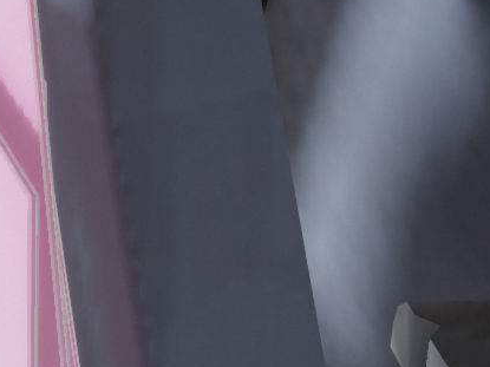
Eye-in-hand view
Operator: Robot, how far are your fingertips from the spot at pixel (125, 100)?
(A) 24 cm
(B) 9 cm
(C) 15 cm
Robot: B
